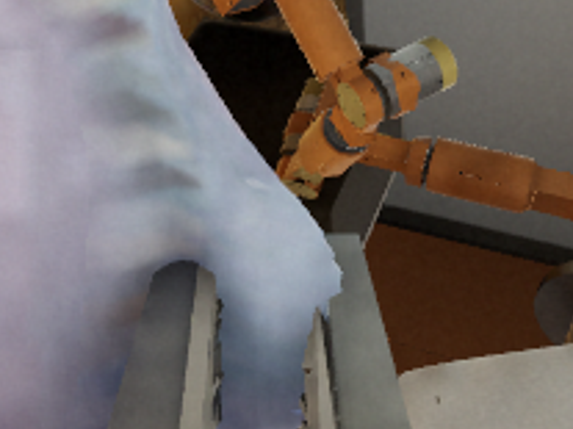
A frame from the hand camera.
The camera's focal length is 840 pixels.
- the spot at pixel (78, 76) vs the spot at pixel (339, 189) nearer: the spot at pixel (78, 76)
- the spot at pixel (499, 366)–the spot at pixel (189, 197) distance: 655 millimeters
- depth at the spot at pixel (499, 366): 711 millimeters
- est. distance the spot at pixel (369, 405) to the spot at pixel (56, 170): 38 millimeters
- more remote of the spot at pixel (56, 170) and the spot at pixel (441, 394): the spot at pixel (441, 394)
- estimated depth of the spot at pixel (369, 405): 82 millimeters
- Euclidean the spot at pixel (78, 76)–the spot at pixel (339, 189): 1947 millimeters
